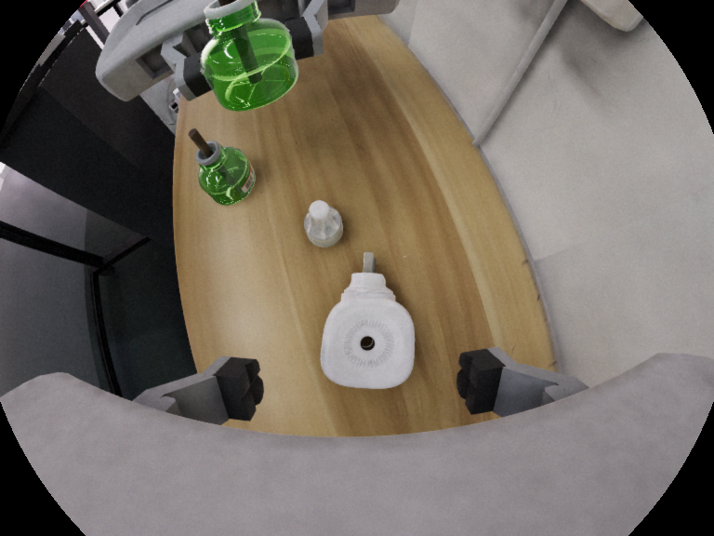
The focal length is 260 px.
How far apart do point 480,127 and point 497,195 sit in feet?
0.227

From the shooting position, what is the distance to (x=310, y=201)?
0.681ft

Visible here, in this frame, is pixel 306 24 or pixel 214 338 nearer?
pixel 306 24

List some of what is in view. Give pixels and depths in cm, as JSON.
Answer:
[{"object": "green liquid bottle", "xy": [269, 69], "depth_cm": 8.5}, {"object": "white mosquito repellent heater", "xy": [390, 364], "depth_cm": 14.5}]

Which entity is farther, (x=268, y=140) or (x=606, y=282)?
(x=268, y=140)

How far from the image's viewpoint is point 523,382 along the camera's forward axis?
0.062 metres

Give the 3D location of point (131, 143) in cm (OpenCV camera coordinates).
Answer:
(-31.4, -17.3, 24.1)

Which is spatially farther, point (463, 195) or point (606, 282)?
point (463, 195)

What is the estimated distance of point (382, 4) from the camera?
0.104 metres

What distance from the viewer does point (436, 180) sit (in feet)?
0.697

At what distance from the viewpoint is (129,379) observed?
794 millimetres

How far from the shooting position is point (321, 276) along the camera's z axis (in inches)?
7.74

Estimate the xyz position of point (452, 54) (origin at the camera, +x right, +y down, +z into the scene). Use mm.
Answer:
(95, -213, 189)

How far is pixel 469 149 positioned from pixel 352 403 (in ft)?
0.808

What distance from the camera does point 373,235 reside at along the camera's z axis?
203 millimetres

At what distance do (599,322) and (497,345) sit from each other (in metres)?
0.088

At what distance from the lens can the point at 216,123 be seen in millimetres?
226

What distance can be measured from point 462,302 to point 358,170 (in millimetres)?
138
